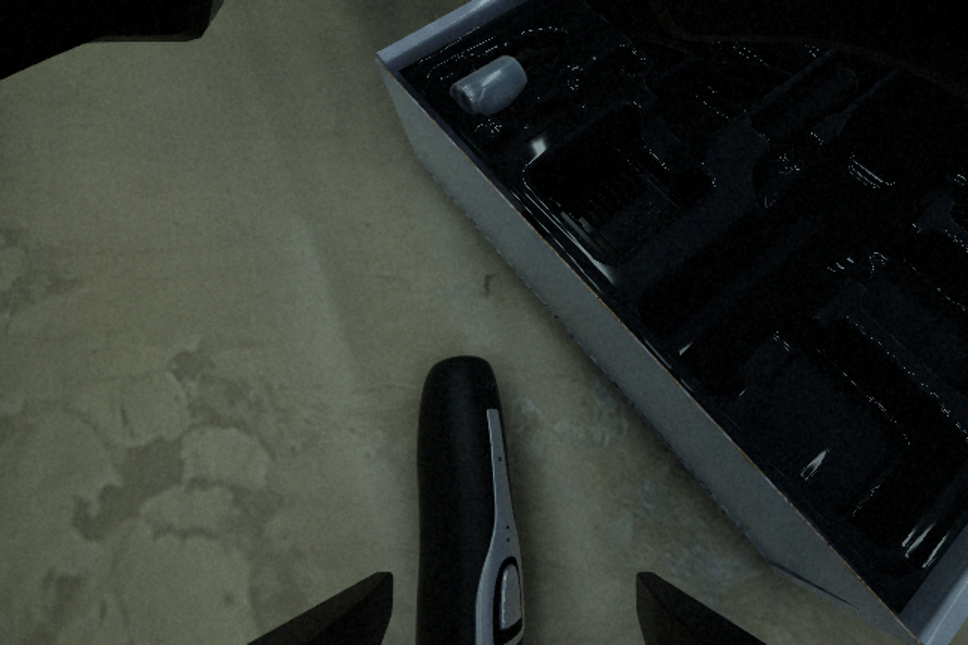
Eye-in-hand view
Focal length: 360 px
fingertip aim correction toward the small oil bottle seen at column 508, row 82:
Left by 0.006 m, up by 0.180 m
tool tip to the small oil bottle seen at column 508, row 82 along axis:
0.053 m
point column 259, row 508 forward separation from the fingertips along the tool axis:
0.068 m
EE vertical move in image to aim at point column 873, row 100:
Up
